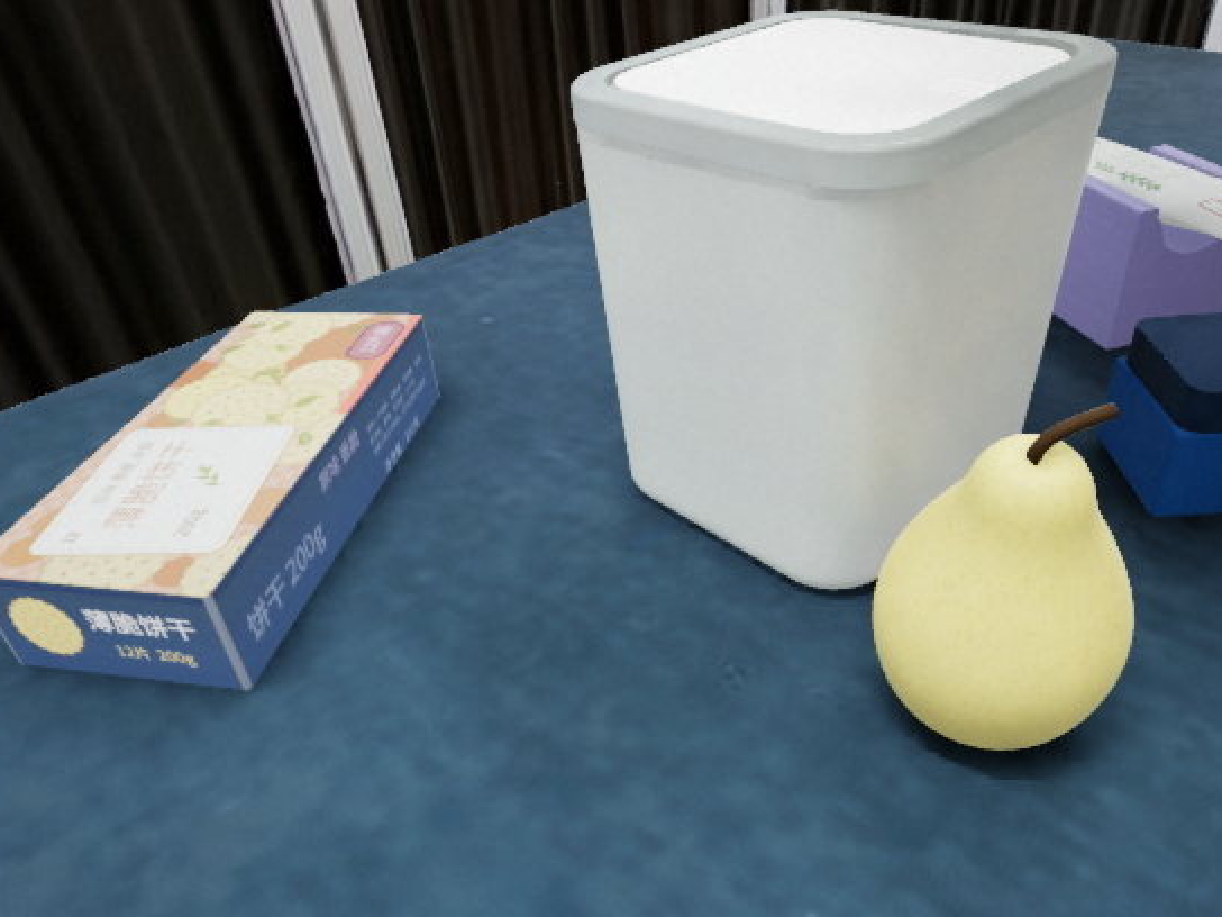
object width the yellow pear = 0.069 metres
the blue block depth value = 0.366 metres
